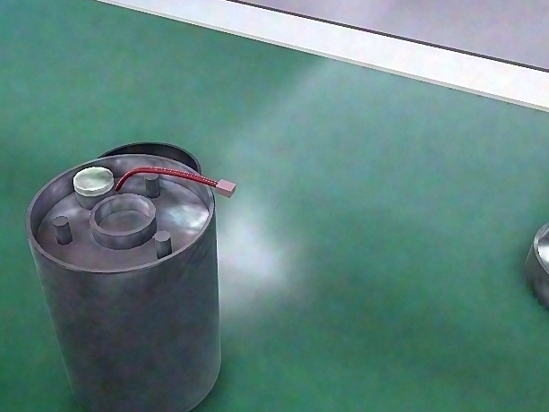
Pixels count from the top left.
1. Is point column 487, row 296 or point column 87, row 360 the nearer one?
Point column 87, row 360 is closer to the camera.
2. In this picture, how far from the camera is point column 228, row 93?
I'd estimate 41.7 centimetres.
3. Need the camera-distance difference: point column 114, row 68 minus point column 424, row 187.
About 9.8 centimetres.
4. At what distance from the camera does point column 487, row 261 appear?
30.0 centimetres from the camera.
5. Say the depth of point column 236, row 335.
Around 26.1 centimetres.
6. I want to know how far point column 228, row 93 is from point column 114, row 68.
I'd say 8.9 centimetres.
